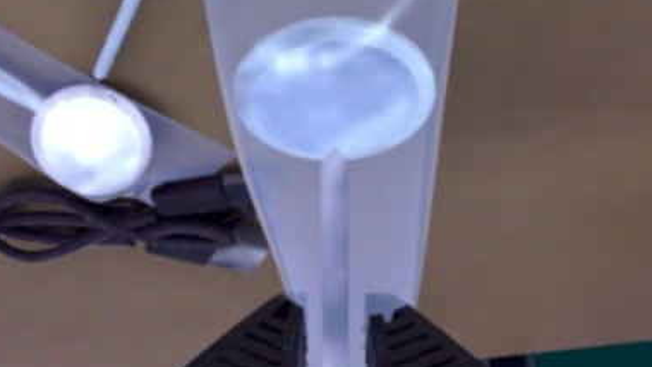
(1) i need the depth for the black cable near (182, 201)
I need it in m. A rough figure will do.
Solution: It's roughly 0.18 m from the lens.
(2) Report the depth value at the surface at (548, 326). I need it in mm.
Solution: The surface at (548, 326) sits about 230 mm away.
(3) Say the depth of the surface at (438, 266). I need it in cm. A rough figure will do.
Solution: I'd say 21 cm.
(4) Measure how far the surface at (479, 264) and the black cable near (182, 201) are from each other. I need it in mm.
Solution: Just about 76 mm.
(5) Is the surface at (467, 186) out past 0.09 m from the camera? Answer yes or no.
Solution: yes
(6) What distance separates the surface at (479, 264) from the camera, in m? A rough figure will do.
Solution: Close to 0.21 m.
